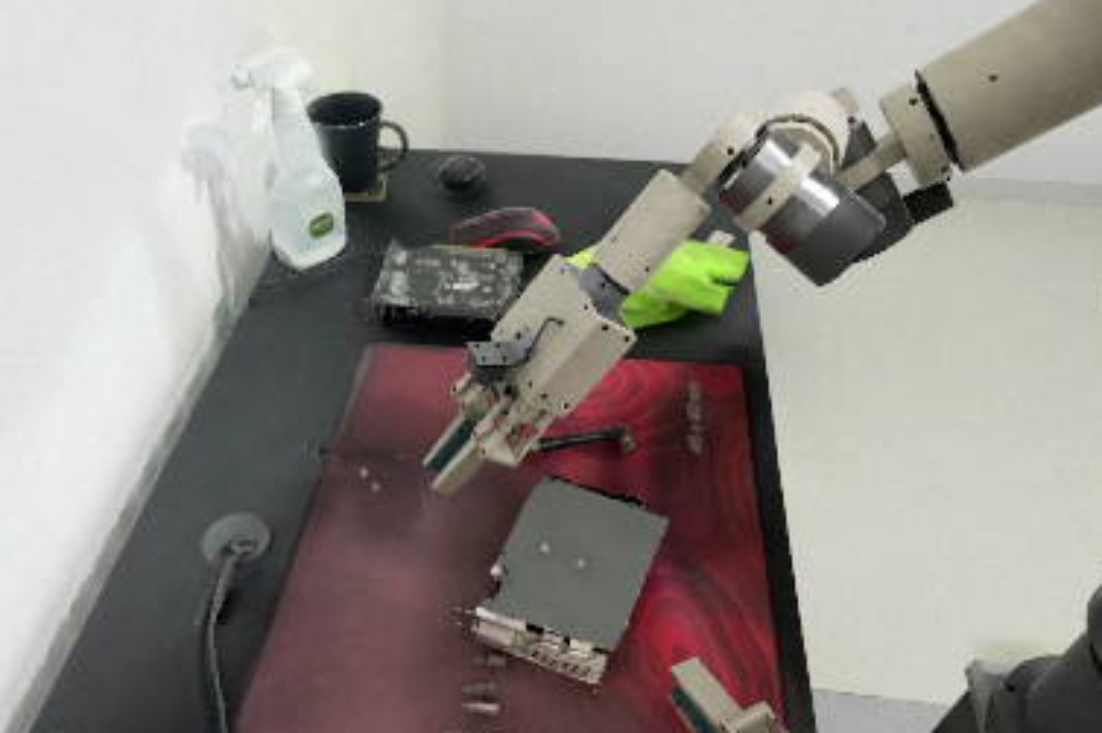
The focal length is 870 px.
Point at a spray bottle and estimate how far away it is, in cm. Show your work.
Pixel: (293, 191)
Opposite edges: (299, 117), (311, 267)
Size in pixels = √((311 - 299)² + (267 - 117)²) = 150 px
True size ≈ 17.1 cm
Distance from the camera = focal length × true size / size in pixels = 870 × 17.1 / 150 = 99.2 cm
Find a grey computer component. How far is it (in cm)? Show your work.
Pixel: (615, 541)
Opposite edges: (503, 551), (634, 604)
Size in pixels = √((634 - 503)² + (604 - 551)²) = 141 px
True size ≈ 11.0 cm
Distance from the camera = focal length × true size / size in pixels = 870 × 11.0 / 141 = 67.9 cm
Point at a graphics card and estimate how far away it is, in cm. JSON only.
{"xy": [413, 278], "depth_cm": 95.3}
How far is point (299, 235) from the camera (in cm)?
98.2
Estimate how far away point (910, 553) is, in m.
1.641
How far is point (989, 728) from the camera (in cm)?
68.2
